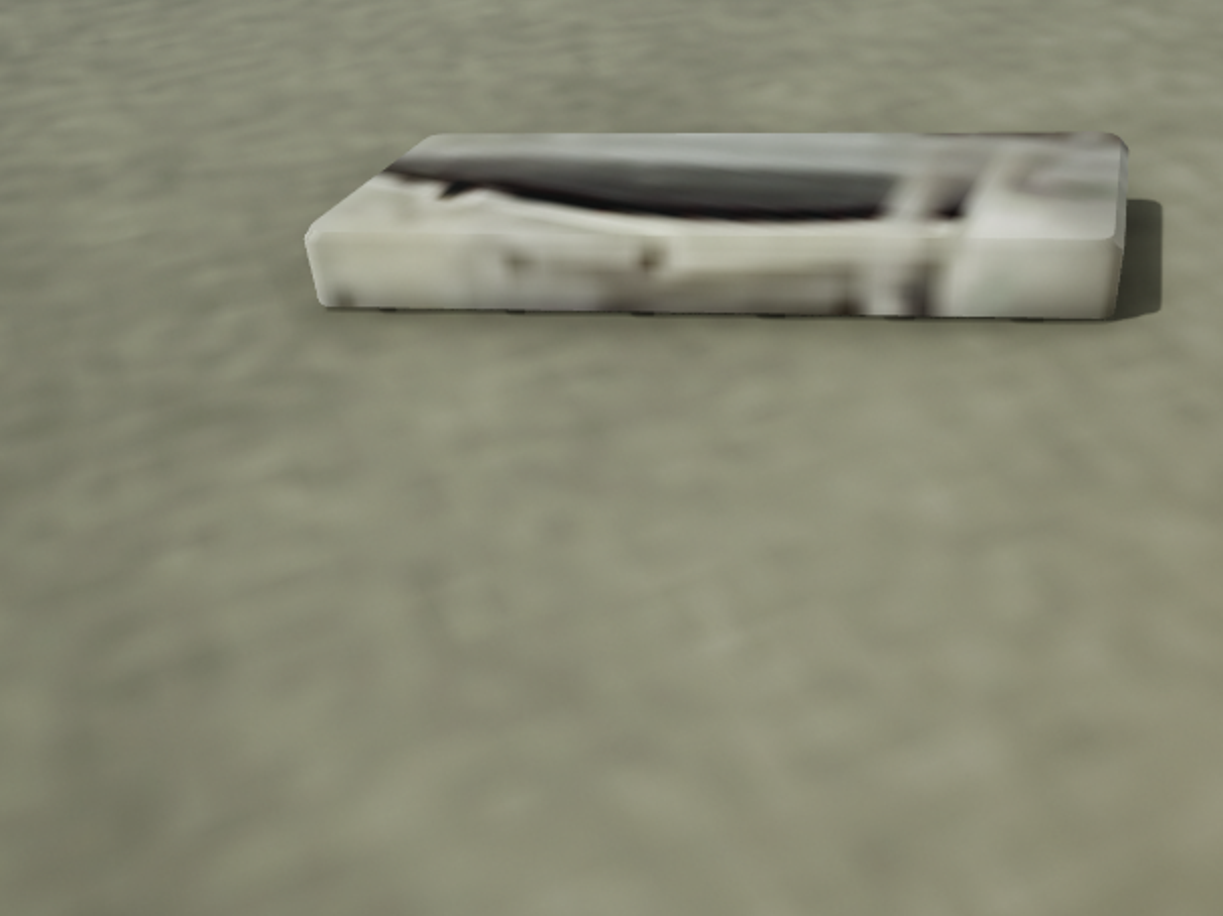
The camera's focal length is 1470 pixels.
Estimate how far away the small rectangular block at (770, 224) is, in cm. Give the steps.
Actual span ≈ 9.2 cm
Opposite edges: (311, 224), (1126, 224)
Span in pixels = 1126 - 311 = 815 px
Depth = focal length × actual span / span in pixels = 1470 × 9.2 / 815 = 16.6 cm
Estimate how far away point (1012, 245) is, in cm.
16.0
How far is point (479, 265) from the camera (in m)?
0.169
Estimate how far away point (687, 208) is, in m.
0.169
